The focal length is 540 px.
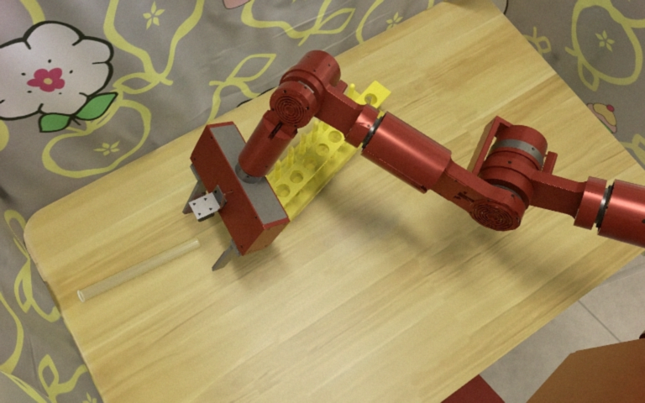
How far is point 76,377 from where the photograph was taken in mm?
762

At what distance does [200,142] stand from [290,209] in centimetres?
22.5

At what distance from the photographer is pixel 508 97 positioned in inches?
39.94

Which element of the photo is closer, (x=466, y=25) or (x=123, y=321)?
(x=123, y=321)

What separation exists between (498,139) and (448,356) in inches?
14.24

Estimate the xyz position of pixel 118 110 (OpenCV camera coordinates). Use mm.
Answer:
(-304, -136, 806)

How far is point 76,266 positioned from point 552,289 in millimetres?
770

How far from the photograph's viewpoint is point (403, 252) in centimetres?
89.6

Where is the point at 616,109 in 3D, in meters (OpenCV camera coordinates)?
(0.523, -0.163, 0.957)

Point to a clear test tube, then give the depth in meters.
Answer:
(89, 290), 0.824 meters

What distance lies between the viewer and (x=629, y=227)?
0.575 m

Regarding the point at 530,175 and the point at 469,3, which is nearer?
the point at 530,175

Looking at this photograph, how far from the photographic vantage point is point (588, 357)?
1.685 ft

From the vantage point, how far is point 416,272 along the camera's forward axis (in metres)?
0.885

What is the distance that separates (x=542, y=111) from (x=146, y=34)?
709 mm

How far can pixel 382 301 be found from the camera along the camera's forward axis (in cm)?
86.5

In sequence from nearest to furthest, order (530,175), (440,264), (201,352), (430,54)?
(530,175), (201,352), (440,264), (430,54)

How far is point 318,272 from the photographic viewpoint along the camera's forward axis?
87.5 centimetres
